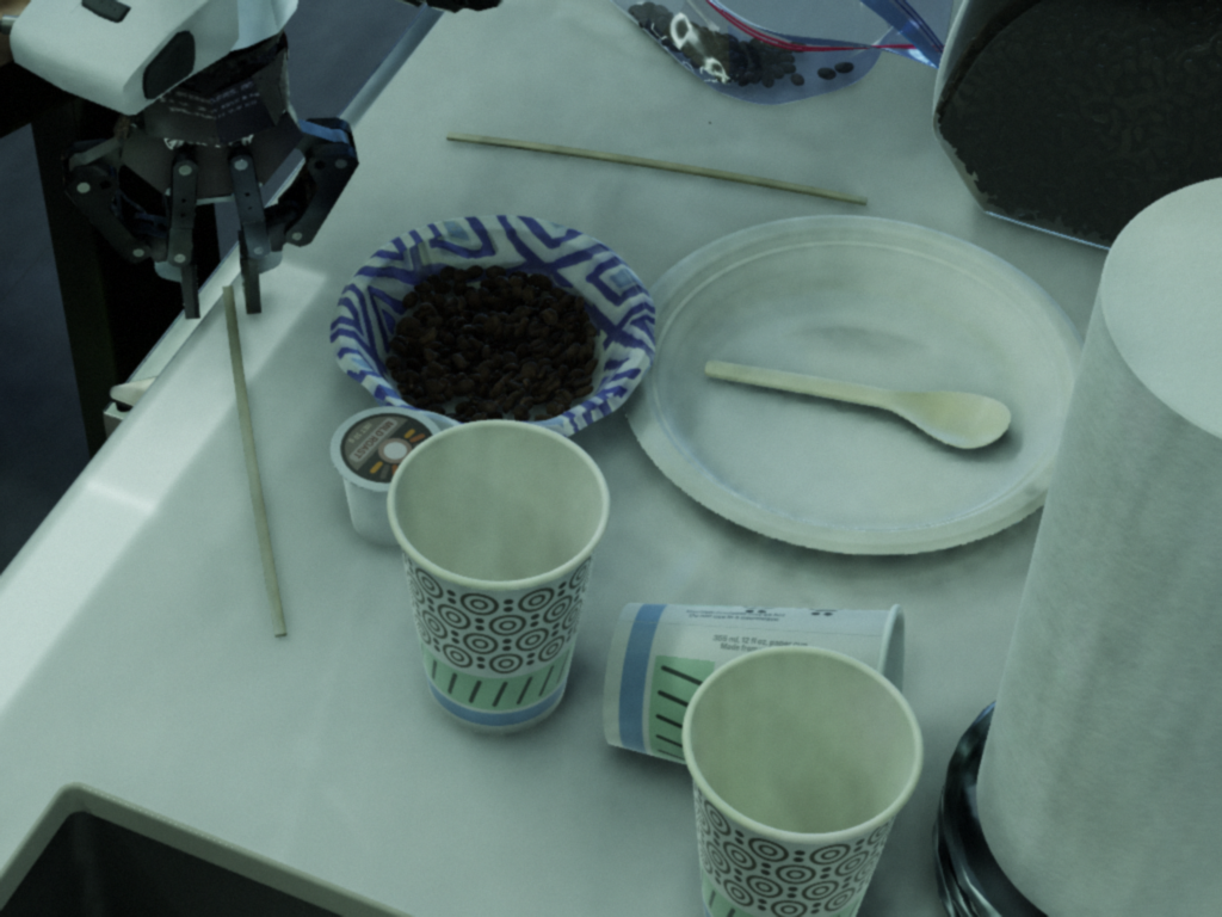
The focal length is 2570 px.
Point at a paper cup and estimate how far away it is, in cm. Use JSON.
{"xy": [504, 610], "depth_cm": 101.2}
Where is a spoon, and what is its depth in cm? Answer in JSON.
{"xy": [951, 417], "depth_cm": 121.8}
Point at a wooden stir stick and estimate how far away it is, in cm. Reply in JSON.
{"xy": [266, 543], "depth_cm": 115.3}
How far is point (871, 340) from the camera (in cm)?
125.6
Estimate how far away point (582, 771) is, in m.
1.08
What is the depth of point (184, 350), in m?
1.24
